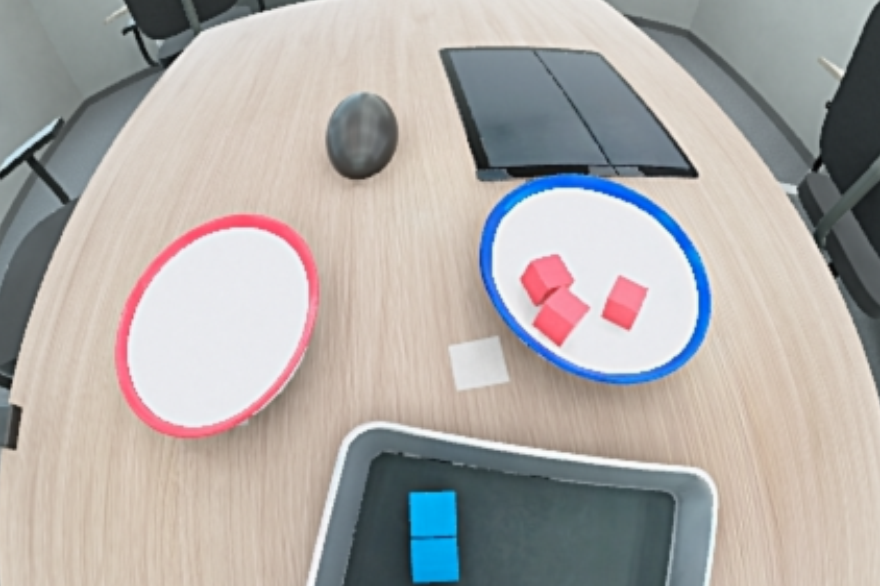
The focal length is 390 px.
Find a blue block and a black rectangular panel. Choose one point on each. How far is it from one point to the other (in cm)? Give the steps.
Blue block: pixel (436, 509), depth ≈ 16.3 cm
Black rectangular panel: pixel (566, 117), depth ≈ 31.1 cm
Gap across the image ≈ 30.2 cm
Depth gap = 31.1 − 16.3 = 14.8 cm
Total distance = √(gap across the image² + depth gap²) = √(30.2² + 14.8²) = 33.6 cm
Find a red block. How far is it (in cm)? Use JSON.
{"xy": [624, 290], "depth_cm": 20.8}
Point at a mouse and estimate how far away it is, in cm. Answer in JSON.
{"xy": [357, 119], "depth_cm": 26.5}
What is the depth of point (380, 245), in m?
0.254
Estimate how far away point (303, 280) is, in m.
0.212
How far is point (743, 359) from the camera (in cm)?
21.5
